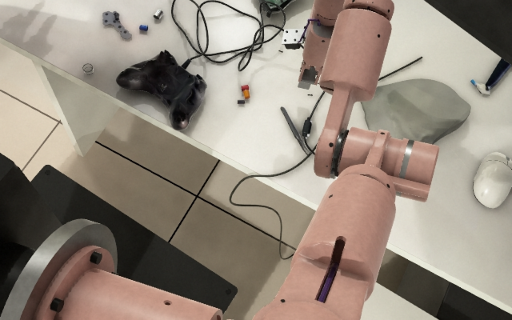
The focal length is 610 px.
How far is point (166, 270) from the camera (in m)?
1.41
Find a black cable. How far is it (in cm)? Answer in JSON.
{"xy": [285, 18], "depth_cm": 112.7}
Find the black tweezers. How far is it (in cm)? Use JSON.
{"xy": [292, 126], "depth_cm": 107.5}
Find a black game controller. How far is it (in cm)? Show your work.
Location: (178, 102)
Endpoints: (140, 61), (199, 108)
Size in pixels = sqrt((199 - 140)^2 + (108 - 61)^2) = 75 px
Real size: about 13.6 cm
Depth = focal length * real size / size in pixels = 610 * 13.6 / 75 = 110.6 cm
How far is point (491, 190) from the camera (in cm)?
103.5
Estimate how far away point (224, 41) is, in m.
1.14
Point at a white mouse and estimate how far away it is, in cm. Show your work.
Location: (493, 195)
Endpoints: (481, 204), (505, 156)
Size in pixels = sqrt((505 - 481)^2 + (204 - 156)^2) = 54 px
Real size: about 9.7 cm
Depth = focal length * real size / size in pixels = 610 * 9.7 / 54 = 109.6 cm
